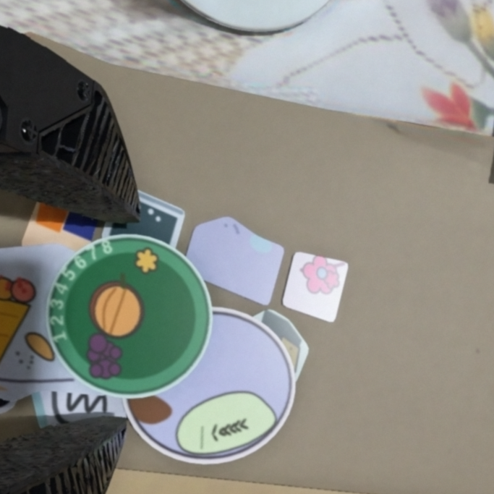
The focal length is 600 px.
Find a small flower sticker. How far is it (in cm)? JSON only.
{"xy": [309, 289], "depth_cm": 21.9}
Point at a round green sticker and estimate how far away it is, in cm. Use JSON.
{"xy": [130, 286], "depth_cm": 20.2}
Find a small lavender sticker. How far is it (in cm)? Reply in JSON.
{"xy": [244, 269], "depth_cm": 21.5}
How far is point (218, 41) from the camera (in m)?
0.23
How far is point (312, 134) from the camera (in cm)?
22.9
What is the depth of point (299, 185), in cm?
22.5
